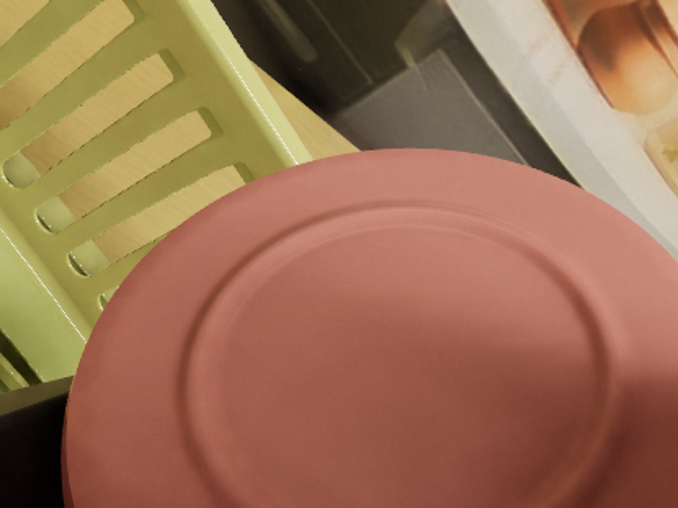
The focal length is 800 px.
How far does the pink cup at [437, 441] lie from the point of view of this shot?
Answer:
About 2.8 inches.
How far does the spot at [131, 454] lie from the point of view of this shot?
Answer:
About 2.8 inches.
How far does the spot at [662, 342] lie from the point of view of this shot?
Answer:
About 3.0 inches.
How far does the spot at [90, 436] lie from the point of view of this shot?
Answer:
About 2.9 inches.
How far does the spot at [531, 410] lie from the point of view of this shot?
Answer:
About 2.8 inches.
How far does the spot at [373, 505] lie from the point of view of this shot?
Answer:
About 2.6 inches.
